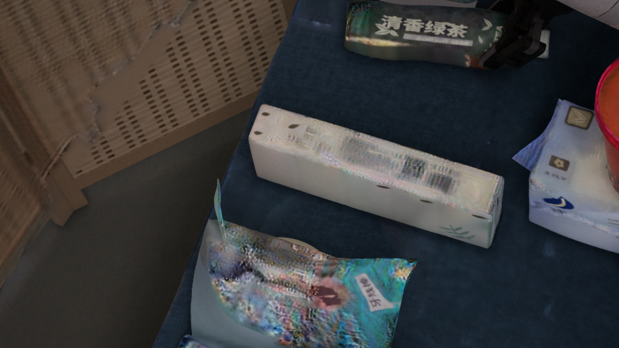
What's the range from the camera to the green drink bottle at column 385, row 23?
Somewhere near 1.61 m.
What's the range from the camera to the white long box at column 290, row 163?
Somewhere near 1.54 m.
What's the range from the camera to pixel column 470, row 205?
Somewhere near 1.47 m.
